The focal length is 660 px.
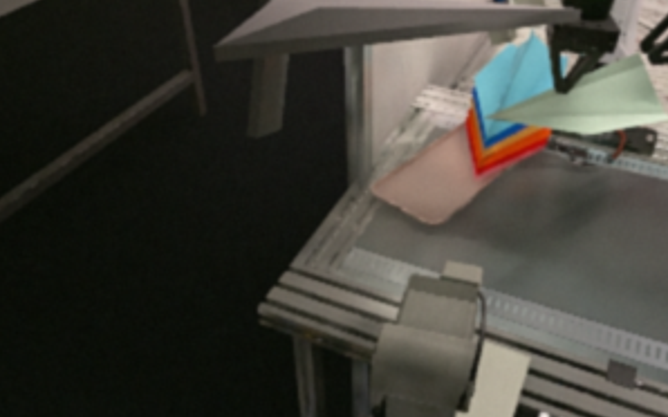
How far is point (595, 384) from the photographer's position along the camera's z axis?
2.332ft

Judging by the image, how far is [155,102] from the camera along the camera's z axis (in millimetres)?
2343

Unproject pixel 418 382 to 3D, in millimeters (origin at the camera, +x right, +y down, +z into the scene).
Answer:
(45, 90, 344)

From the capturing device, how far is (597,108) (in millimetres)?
777

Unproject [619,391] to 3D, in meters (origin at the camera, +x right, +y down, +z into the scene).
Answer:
(0.312, 0.197, 0.703)

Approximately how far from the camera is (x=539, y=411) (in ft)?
2.27

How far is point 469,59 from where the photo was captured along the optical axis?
1413mm

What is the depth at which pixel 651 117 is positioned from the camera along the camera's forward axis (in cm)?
75.0

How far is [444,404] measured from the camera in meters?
0.35

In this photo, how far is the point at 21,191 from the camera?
1944 millimetres
